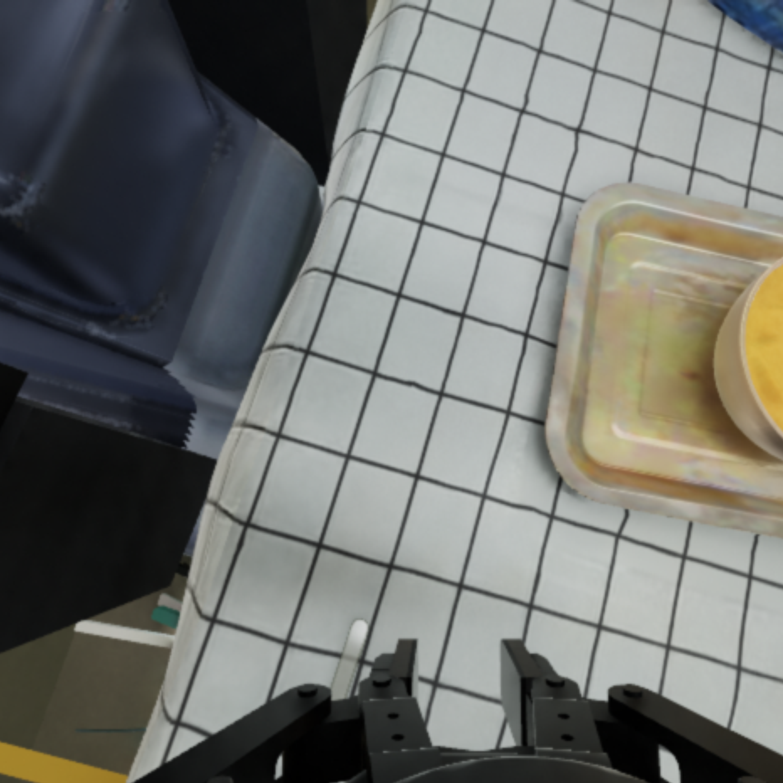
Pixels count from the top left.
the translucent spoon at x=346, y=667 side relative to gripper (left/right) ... Left
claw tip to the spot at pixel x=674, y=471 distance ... 176 mm
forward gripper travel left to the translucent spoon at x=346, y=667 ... 80 mm
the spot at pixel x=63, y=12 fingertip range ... 375 mm
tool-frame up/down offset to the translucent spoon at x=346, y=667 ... Down 26 mm
